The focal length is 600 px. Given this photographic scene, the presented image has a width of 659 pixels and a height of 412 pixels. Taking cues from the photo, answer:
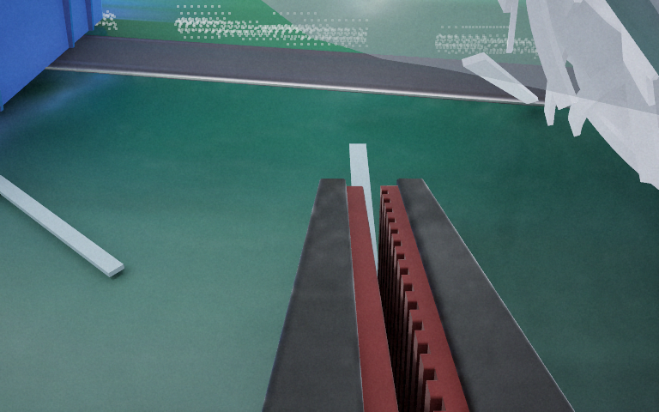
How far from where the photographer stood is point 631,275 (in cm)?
15.1

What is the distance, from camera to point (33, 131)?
0.682ft

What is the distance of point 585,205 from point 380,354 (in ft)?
0.45

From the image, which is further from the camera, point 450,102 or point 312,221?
point 450,102

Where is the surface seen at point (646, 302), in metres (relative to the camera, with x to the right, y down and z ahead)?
(0.076, 0.023, 0.143)

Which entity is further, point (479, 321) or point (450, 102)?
point (450, 102)

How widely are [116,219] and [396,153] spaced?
0.296 ft

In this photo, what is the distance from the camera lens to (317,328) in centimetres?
6.1

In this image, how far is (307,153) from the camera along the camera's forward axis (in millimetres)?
198

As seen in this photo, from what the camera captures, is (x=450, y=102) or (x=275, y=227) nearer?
(x=275, y=227)

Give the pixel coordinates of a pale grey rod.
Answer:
(91, 249)

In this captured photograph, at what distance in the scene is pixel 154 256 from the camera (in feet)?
0.51

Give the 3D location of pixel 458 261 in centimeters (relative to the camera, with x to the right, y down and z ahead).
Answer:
(1.6, 0.7, 7.5)

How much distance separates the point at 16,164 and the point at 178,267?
0.08m

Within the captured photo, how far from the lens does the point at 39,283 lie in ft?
0.48

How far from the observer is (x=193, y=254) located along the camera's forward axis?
6.14 inches

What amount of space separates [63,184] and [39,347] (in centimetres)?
6.6

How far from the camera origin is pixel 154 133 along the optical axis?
0.681 feet
